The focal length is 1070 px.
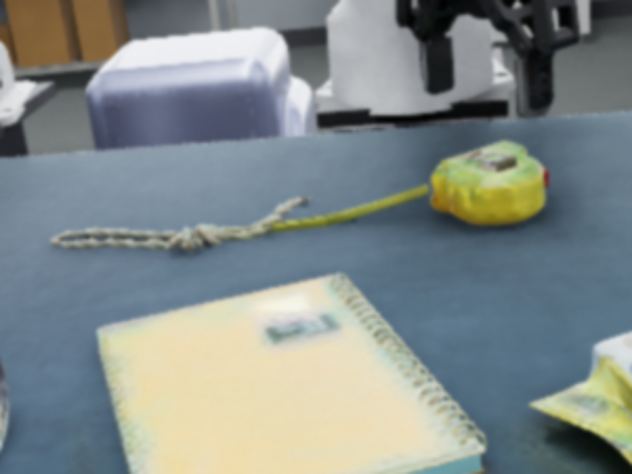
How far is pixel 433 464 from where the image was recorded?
0.459 metres

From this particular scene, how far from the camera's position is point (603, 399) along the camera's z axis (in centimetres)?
47.7

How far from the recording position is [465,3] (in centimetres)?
68.2

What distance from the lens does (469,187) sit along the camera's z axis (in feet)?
2.320

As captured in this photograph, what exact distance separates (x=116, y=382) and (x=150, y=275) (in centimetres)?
15.8

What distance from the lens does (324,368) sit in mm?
544

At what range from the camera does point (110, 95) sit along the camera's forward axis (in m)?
1.139

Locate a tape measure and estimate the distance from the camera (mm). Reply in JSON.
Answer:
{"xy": [488, 183], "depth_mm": 703}

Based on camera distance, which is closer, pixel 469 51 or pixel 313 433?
pixel 313 433

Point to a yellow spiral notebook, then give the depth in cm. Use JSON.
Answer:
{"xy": [204, 389], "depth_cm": 53.6}

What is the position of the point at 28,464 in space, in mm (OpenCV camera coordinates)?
(-136, 108, 507)

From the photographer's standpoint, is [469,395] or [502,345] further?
[502,345]

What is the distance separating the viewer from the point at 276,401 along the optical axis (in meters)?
0.518

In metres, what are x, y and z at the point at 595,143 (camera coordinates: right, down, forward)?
(0.219, -0.074, 0.853)

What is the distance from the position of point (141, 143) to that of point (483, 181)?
0.546 metres

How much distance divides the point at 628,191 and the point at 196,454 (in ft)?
1.317

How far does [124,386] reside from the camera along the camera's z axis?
545 millimetres

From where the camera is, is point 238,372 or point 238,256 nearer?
point 238,372

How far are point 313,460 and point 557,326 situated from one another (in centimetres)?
17.9
